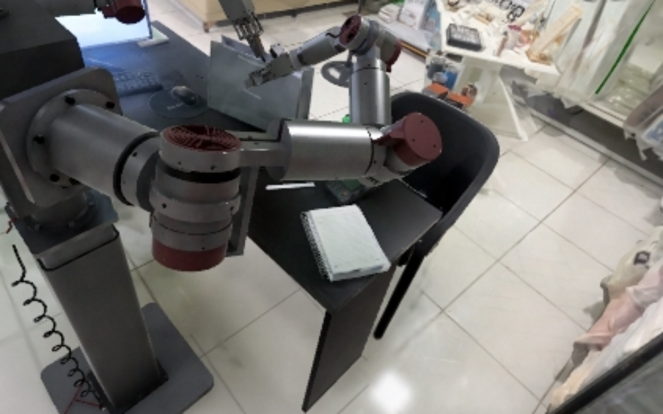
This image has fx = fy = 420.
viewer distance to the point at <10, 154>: 50.7 cm
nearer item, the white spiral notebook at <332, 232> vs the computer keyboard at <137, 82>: the white spiral notebook
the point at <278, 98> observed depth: 127.4 cm
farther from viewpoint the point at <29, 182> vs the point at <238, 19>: the point at <238, 19>
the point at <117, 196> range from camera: 50.9 cm
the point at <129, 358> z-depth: 125.7 cm
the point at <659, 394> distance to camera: 119.3 cm
